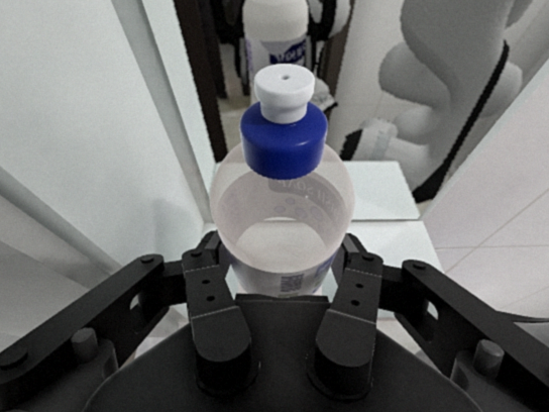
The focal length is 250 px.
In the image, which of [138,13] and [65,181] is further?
[138,13]

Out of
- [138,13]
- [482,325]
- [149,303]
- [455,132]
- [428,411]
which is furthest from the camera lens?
[455,132]

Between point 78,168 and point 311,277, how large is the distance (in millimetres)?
114

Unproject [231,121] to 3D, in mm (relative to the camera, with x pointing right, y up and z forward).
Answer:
(-33, 66, 196)

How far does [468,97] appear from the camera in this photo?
18.3cm

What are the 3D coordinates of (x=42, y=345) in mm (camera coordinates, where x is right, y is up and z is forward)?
(-57, -35, 63)

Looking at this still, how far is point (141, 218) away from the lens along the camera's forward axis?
0.168 metres

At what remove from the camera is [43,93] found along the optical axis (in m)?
0.096

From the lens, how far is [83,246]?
0.127 m

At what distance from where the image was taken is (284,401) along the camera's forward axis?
5.2 centimetres

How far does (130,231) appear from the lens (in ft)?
0.509

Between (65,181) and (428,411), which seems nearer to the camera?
(428,411)

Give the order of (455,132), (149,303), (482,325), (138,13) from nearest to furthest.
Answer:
(482,325)
(149,303)
(138,13)
(455,132)

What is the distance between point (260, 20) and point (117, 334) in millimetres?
164

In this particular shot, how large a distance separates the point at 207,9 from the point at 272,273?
144mm

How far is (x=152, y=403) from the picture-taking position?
0.051 m

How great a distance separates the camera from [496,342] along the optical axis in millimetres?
66

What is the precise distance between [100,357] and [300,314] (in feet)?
0.183

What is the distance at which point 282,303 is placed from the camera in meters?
0.081

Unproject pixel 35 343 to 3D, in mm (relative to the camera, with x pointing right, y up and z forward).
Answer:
(-60, -34, 63)

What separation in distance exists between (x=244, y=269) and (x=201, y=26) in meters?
0.138

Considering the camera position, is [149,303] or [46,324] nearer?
[46,324]

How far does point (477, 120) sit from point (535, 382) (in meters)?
0.203
